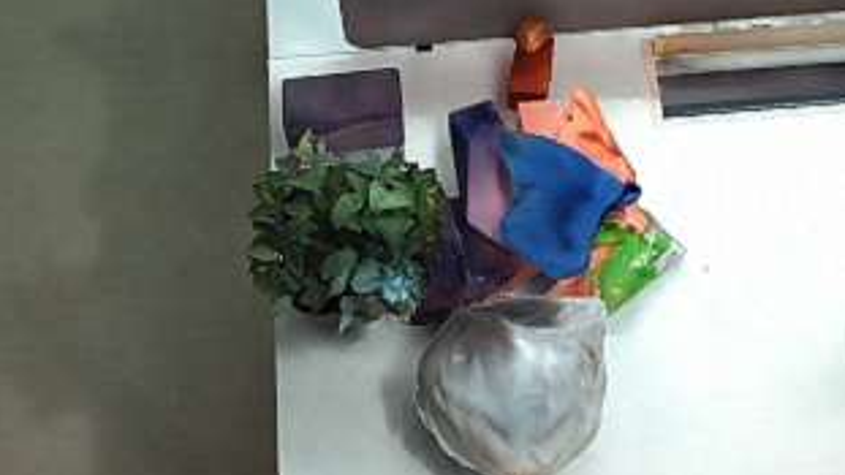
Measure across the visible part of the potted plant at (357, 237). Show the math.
Physical size ≈ 21.2 cm
Opposite edges: (250, 219), (439, 251)
Apparent size = √((439 - 250)² + (251 - 219)²) = 192 px
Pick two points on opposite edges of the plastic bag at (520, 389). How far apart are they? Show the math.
Physical size ≈ 21.5 cm
Opposite edges: (416, 394), (608, 386)
Apparent size = √((608 - 416)² + (394 - 386)²) = 192 px
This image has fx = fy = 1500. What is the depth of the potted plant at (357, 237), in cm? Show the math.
Distance from the camera = focal length × physical size / apparent size = 1500 × 21.2 / 192 = 165.6 cm
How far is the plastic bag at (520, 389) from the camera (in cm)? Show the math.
Distance from the camera = focal length × physical size / apparent size = 1500 × 21.5 / 192 = 168.0 cm
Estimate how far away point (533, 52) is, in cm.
194.1
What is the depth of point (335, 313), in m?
1.738
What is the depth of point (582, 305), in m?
1.699
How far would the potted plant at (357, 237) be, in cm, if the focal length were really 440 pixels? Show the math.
Distance from the camera = focal length × physical size / apparent size = 440 × 21.2 / 192 = 48.6 cm
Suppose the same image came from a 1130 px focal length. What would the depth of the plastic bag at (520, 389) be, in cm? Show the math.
Distance from the camera = focal length × physical size / apparent size = 1130 × 21.5 / 192 = 126.5 cm
